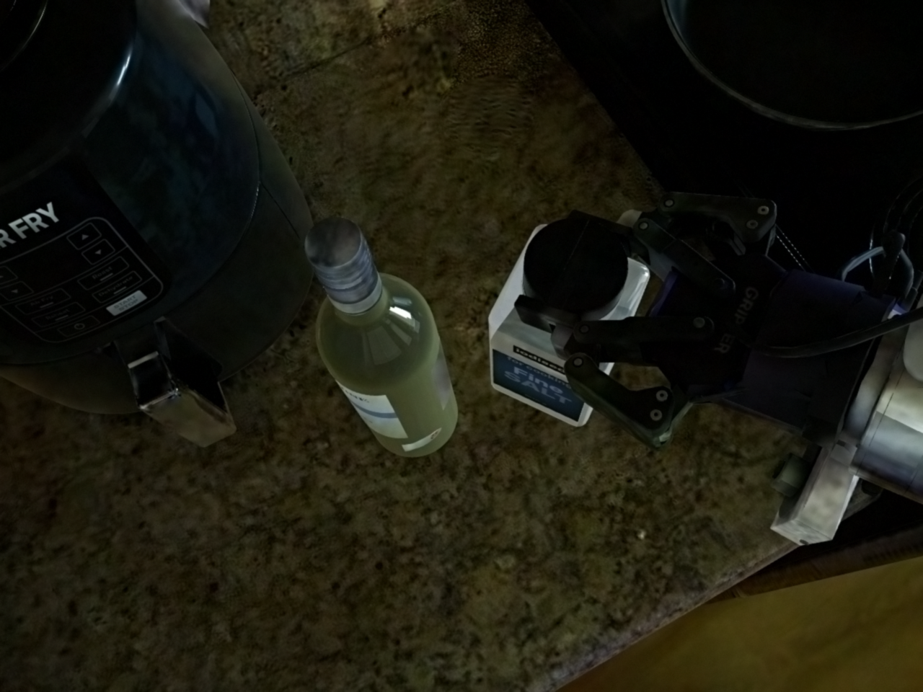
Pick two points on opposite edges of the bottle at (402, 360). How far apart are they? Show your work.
Physical span ≈ 7.0 cm
Opposite edges: (338, 384), (442, 347)
Span in the image = √((442 − 338)² + (384 − 347)²) = 110 px
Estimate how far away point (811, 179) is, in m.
0.67
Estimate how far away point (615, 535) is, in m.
0.63
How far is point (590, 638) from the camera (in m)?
0.61
